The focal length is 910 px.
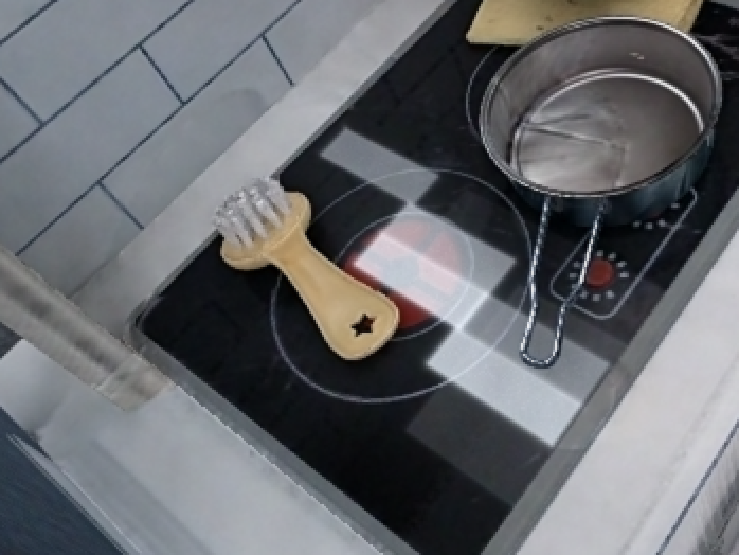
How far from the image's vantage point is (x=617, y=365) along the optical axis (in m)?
0.32

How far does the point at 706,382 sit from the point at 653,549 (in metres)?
0.06

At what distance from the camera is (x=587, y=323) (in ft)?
1.08

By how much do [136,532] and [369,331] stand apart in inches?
4.19

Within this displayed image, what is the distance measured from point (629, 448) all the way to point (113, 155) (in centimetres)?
24.9

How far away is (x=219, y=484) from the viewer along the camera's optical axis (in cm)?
35.7

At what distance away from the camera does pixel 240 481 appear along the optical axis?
354mm

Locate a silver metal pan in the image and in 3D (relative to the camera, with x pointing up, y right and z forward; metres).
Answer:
(636, 151), at (0.051, 0.110, 0.361)

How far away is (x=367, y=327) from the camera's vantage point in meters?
0.36

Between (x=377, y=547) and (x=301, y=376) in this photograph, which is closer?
(x=377, y=547)

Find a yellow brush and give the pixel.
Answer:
[325,284]

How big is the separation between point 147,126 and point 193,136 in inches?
1.00

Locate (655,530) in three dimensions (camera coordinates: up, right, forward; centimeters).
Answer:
(-8.0, 9.1, 28.9)

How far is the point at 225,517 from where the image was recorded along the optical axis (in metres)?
0.35

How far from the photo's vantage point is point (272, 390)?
0.36 m

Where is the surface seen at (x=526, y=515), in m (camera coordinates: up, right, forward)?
(-0.077, 0.052, 0.303)

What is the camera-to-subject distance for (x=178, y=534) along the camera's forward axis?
1.155 feet
